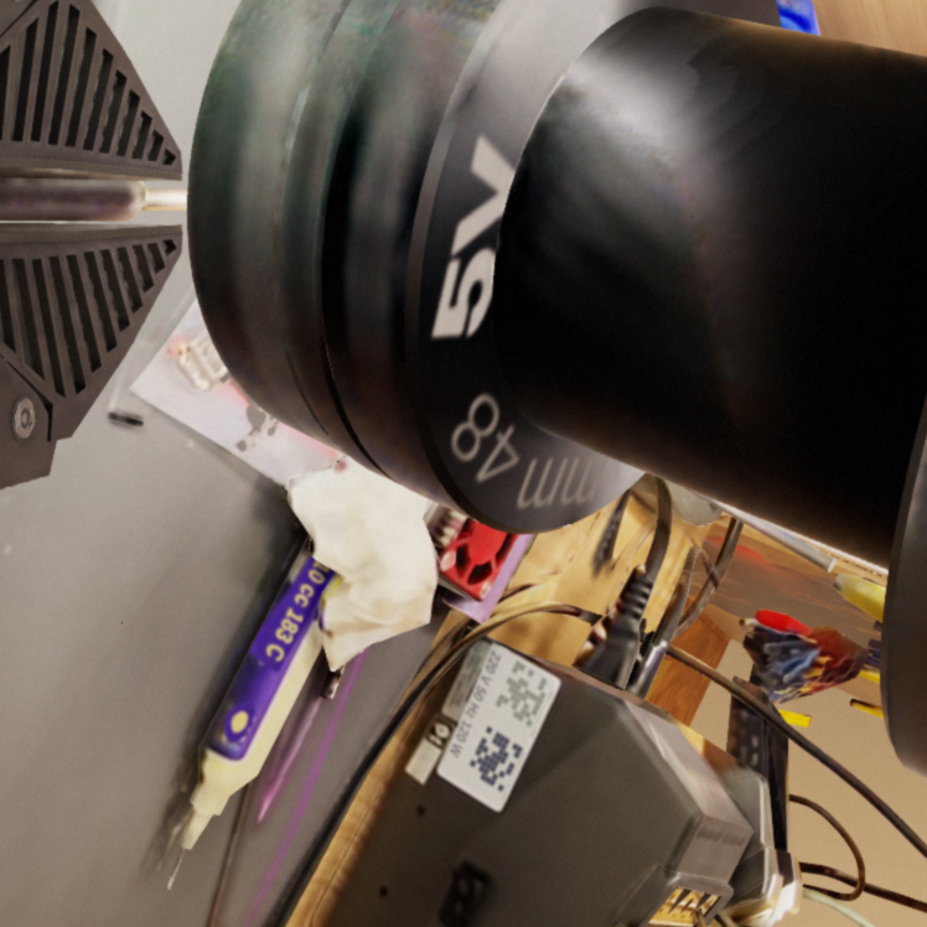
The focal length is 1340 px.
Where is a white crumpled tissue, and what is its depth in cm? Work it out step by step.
Location: (374, 518)
Opposite edges: (326, 566), (432, 541)
Apparent size = sqrt((432 - 326)^2 + (566 - 541)^2) = 109 px
Actual size ≈ 3.3 cm
Distance from the camera = focal length * actual size / apparent size = 1340 * 3.3 / 109 = 40.6 cm
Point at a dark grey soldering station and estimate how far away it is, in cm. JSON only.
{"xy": [532, 808], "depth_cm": 46.8}
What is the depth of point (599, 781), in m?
0.465
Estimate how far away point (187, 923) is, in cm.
41.9
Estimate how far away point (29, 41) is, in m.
0.157
